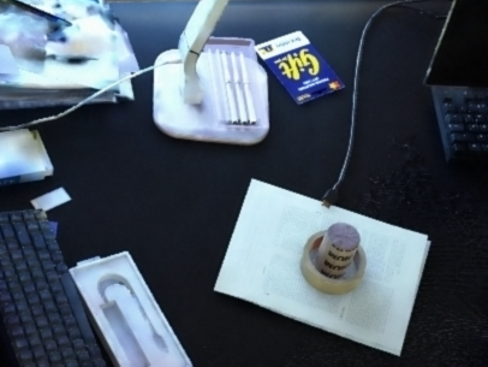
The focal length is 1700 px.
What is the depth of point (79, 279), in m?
2.355
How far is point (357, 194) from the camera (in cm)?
261.3
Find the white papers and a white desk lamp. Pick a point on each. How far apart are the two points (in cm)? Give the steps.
White papers: at (381, 305), depth ≈ 246.8 cm
White desk lamp: at (190, 93), depth ≈ 262.8 cm
Gap across the image ≈ 41.8 cm
Depth gap = 262.8 - 246.8 = 16.0 cm
Distance = √(gap across the image² + depth gap²) = √(41.8² + 16.0²) = 44.8 cm
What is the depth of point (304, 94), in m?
2.729
